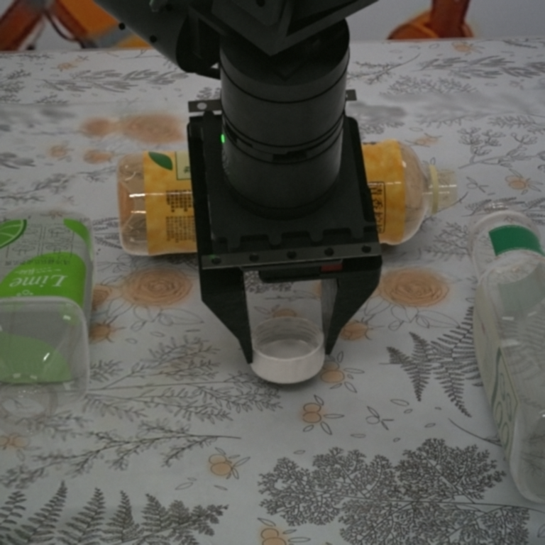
The spot at (x=494, y=145) appears at a camera distance of 105.4 cm.
The estimated depth of the white bottle cap @ (x=295, y=341) from the camera is 84.2 cm.
Seen from the camera, the spot at (x=451, y=147) lies at a depth of 105.1 cm.
Between the spot at (x=411, y=309) and the white bottle cap @ (x=295, y=341), the distance is 8.5 cm.
Measured in 3D, the distance from the spot at (x=494, y=145) to the spot at (x=380, y=9) is 20.9 cm.
